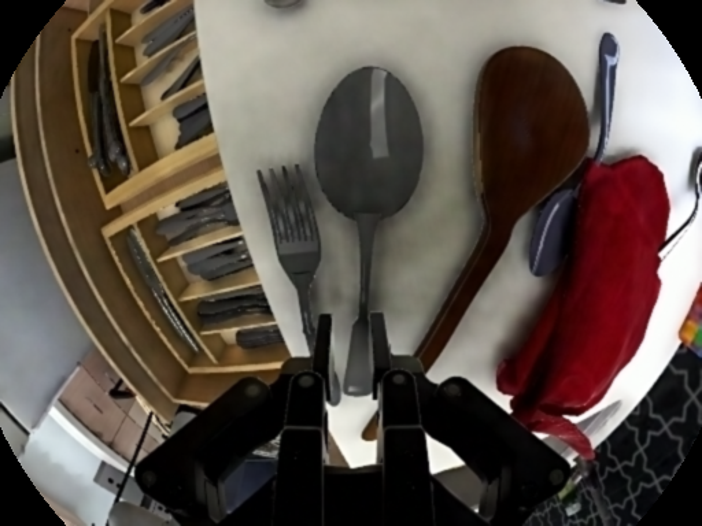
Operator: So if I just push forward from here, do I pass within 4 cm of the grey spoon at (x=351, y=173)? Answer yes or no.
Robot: No
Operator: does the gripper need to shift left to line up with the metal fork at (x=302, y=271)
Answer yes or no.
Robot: Yes
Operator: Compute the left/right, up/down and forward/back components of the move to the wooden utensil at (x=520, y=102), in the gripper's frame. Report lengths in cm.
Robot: Go 7.4 cm to the right, 11.1 cm up and 0.8 cm forward.
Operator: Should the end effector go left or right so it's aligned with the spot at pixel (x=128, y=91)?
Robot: Left.
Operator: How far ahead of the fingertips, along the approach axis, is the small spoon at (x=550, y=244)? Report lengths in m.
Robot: About 0.012 m.
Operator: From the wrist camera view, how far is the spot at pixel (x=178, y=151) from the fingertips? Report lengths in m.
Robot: Around 0.259 m, I'd say.
